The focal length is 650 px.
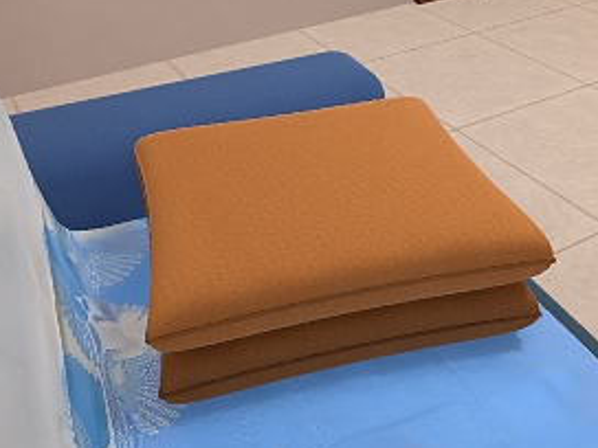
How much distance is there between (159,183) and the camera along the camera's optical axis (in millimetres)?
901

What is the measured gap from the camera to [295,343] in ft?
2.669

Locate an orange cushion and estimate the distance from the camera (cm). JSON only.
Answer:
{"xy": [324, 238], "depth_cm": 78.2}

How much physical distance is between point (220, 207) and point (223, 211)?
10mm

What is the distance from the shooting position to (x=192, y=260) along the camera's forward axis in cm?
76.0

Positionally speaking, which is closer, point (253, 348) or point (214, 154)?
point (253, 348)

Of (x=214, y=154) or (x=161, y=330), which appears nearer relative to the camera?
(x=161, y=330)

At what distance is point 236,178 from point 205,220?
3.82 inches

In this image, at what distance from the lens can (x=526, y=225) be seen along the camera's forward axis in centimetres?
80.6

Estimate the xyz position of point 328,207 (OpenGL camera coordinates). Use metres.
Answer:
(0.038, 0.021, -0.828)

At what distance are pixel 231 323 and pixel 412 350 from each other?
10.36 inches

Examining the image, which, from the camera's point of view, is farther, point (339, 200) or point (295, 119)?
point (295, 119)

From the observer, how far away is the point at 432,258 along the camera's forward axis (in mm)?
783

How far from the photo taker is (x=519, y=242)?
0.797 meters

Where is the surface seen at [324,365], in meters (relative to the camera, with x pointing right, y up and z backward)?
(0.033, -0.183, -0.851)

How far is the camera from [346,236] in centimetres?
78.5

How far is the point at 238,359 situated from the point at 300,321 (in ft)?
0.288

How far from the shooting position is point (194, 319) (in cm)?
73.8
